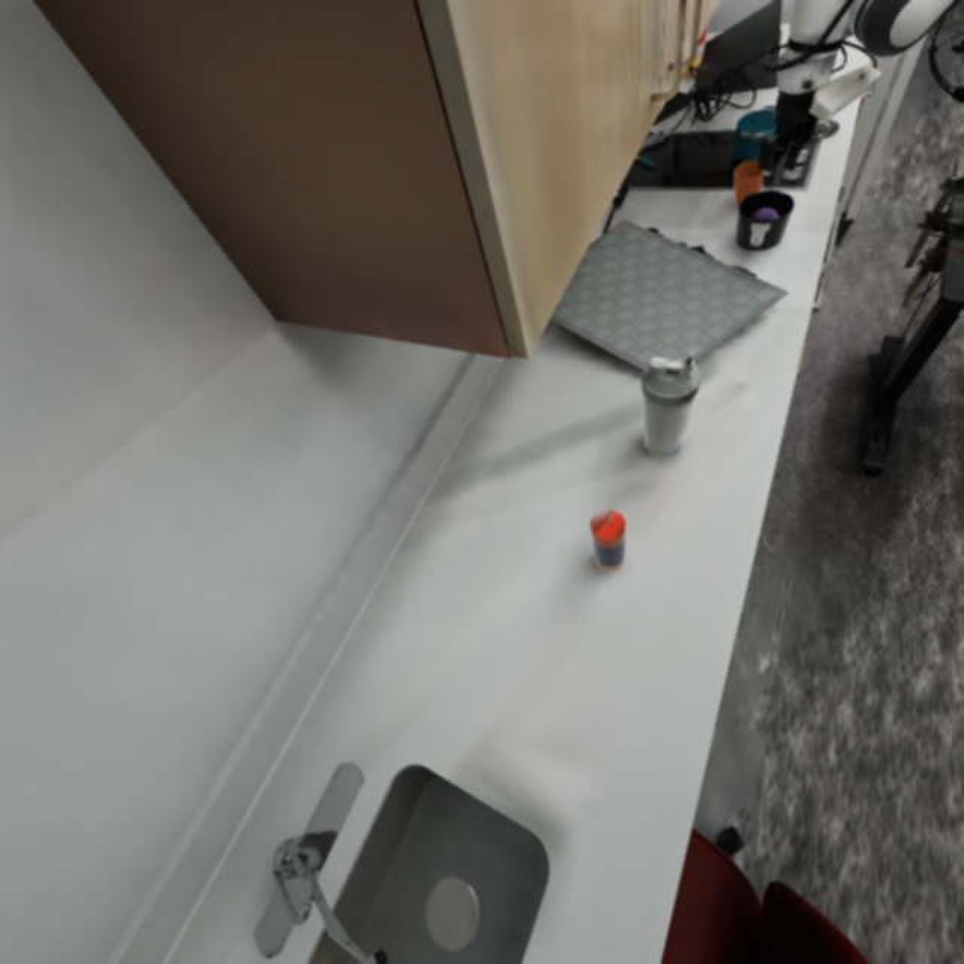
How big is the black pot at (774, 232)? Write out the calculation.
Physical size ≈ 14.3 cm
Edge pixels: (758, 251), (768, 190)
Apparent size = √((768 − 758)² + (251 − 190)²) = 62 px
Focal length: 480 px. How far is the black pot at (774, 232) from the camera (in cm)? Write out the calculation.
Distance from the camera = focal length × physical size / apparent size = 480 × 14.3 / 62 = 110.7 cm
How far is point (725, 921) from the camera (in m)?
0.83
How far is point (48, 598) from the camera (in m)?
0.47
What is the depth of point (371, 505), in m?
0.89
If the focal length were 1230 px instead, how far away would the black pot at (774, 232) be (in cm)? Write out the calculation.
Distance from the camera = focal length × physical size / apparent size = 1230 × 14.3 / 62 = 283.7 cm
